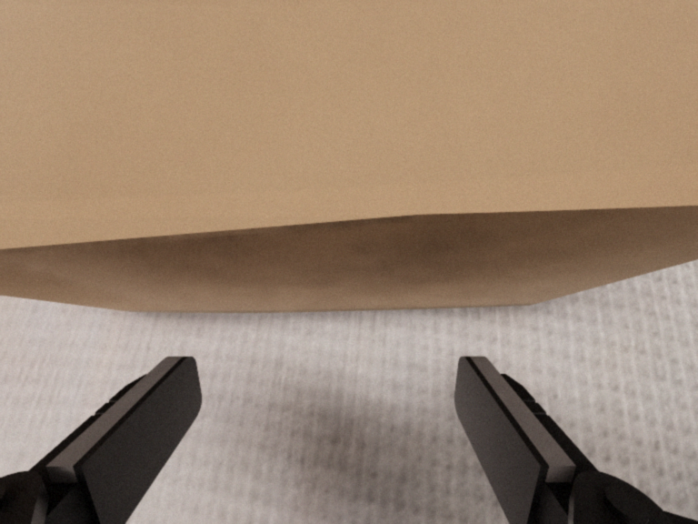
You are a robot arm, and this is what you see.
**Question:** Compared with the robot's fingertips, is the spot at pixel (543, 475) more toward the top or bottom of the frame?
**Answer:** bottom

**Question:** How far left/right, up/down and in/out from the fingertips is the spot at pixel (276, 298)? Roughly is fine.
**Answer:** 3 cm to the left, 1 cm up and 4 cm forward

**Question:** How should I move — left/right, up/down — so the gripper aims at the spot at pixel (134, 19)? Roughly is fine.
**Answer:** 5 cm to the left and 10 cm up

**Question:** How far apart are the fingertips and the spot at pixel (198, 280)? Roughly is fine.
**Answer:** 6 cm

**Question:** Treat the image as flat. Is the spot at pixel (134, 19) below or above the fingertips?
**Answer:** above

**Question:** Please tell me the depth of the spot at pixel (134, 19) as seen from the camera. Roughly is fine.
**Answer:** 7 cm

